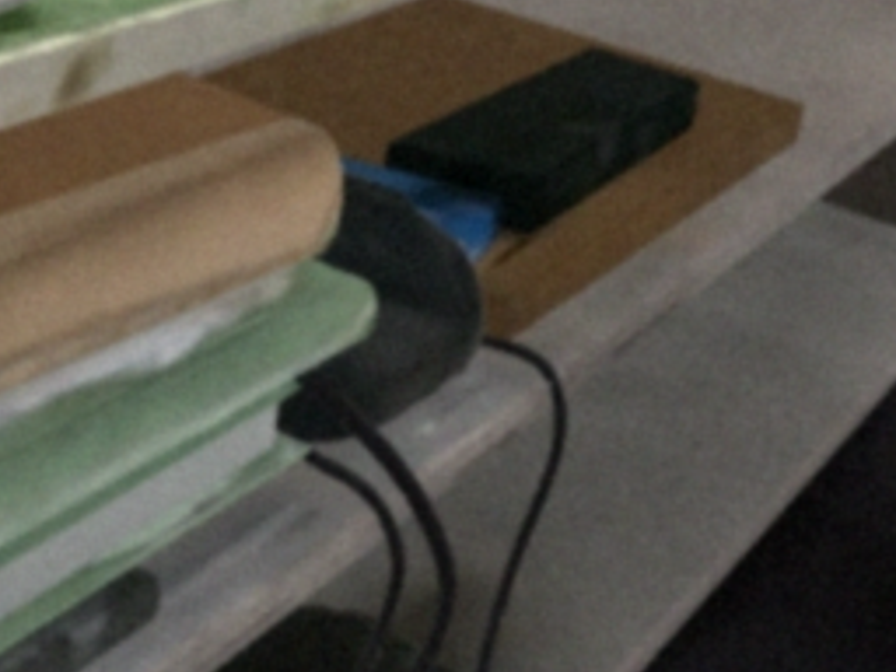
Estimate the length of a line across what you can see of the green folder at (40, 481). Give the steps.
Actual size: about 2.3 cm
Endpoints: (17, 441), (59, 513)
Apparent size = sqrt((59 - 17)^2 + (513 - 441)^2) = 83 px
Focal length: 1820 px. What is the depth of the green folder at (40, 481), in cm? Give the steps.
Depth = focal length * actual size / apparent size = 1820 * 2.3 / 83 = 50.4 cm
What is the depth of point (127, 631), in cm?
58.4
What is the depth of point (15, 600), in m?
0.555
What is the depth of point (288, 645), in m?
0.944
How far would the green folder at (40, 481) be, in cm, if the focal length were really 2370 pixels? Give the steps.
Depth = focal length * actual size / apparent size = 2370 * 2.3 / 83 = 65.7 cm
